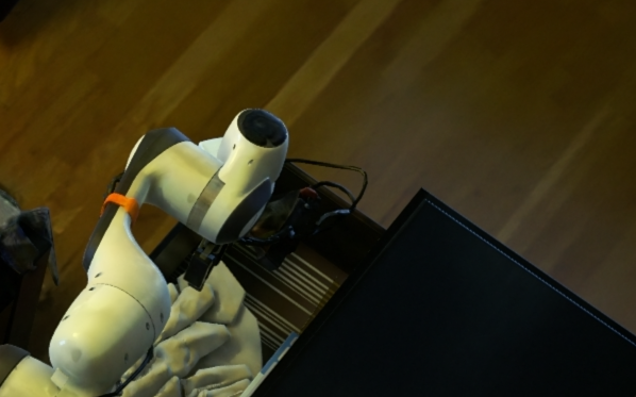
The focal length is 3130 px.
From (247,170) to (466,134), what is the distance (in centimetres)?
196.4

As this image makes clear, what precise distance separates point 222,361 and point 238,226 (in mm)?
387

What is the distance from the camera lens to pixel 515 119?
6017mm

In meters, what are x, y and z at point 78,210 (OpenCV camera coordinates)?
(-0.439, 0.021, 5.717)

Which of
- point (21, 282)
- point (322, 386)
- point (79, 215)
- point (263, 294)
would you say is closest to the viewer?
point (322, 386)

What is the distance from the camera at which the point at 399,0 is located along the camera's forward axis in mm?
6107

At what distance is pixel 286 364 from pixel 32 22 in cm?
179.5

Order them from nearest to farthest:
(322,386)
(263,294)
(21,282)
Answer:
(322,386), (263,294), (21,282)

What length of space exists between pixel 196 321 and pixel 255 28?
1712 millimetres

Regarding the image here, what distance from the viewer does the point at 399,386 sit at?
4289mm

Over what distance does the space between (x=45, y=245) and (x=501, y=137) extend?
1.207m

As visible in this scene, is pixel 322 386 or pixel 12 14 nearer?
pixel 322 386

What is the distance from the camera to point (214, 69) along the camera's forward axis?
233.69 inches

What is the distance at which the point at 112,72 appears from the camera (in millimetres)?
5885

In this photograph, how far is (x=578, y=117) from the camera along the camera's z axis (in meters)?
6.050

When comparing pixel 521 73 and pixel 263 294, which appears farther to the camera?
pixel 521 73

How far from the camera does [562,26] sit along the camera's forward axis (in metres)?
6.155

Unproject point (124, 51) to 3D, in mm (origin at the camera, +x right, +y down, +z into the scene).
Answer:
(-365, -278, 5916)

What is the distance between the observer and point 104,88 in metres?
5.864

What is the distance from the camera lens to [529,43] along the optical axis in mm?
6117

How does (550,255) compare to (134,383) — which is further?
(550,255)

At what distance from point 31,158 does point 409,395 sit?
5.394 ft

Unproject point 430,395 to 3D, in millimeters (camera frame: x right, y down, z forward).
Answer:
(154, 270, 4292)
